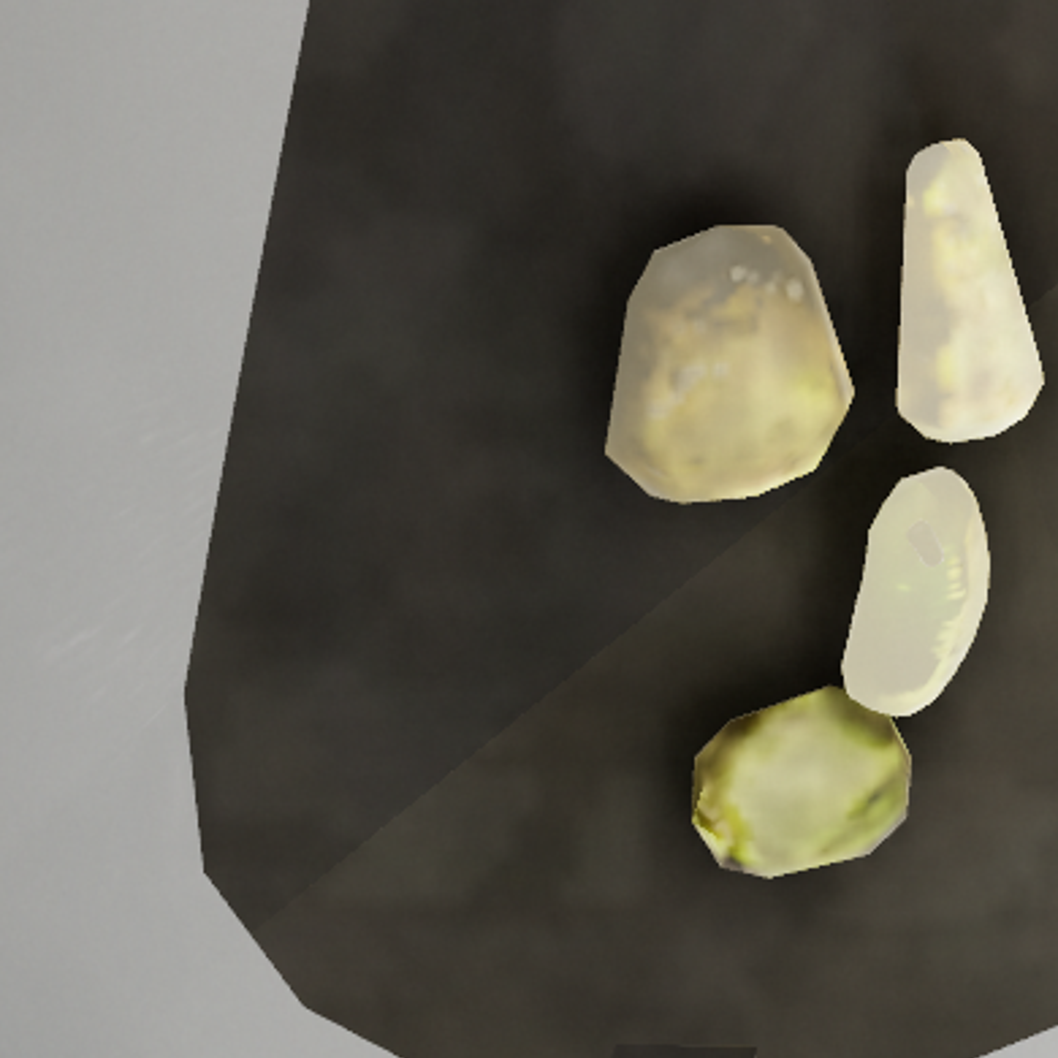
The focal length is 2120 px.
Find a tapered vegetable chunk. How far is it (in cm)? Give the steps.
Position in the image: (972, 329)
Endpoints: (971, 147), (971, 439)
Size in pixels = 439 - 147 = 292 px
Actual size: about 2.7 cm
Distance from the camera = focal length * actual size / size in pixels = 2120 * 2.7 / 292 = 19.6 cm
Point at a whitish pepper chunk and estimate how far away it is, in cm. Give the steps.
Position in the image: (912, 655)
Endpoints: (897, 716), (947, 469)
Size in pixels = sqrt((947 - 897)^2 + (716 - 469)^2) = 252 px
Actual size: about 2.6 cm
Distance from the camera = focal length * actual size / size in pixels = 2120 * 2.6 / 252 = 21.9 cm
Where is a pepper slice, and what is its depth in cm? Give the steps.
Position in the image: (722, 424)
Endpoints: (729, 225), (729, 499)
Size in pixels = 499 - 225 = 274 px
Actual size: about 2.5 cm
Distance from the camera = focal length * actual size / size in pixels = 2120 * 2.5 / 274 = 19.3 cm
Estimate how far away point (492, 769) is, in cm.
22.2
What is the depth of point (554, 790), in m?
0.226
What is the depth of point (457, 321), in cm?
18.7
